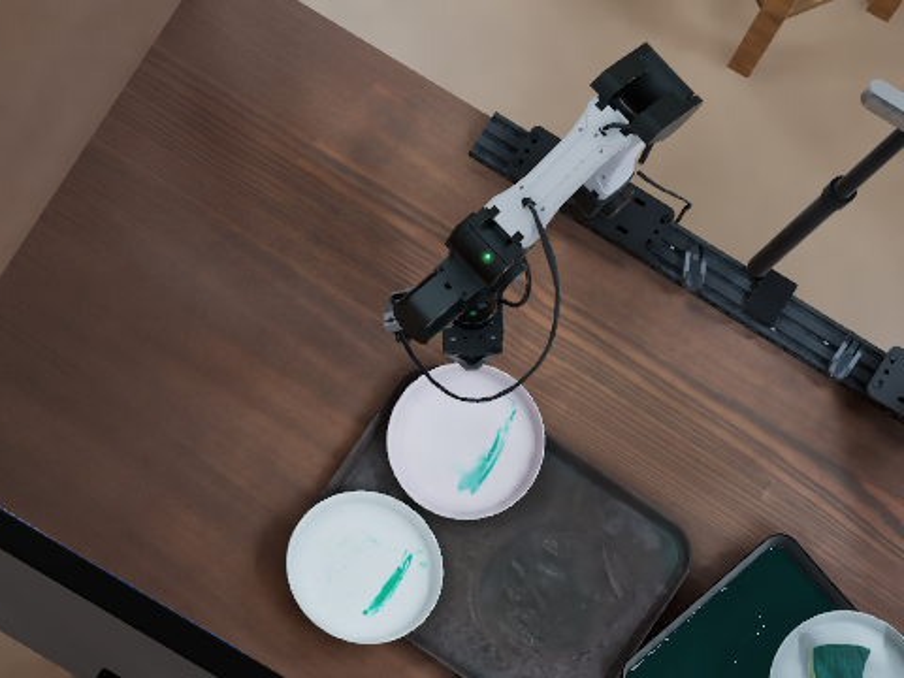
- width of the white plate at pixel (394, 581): 0.2 m
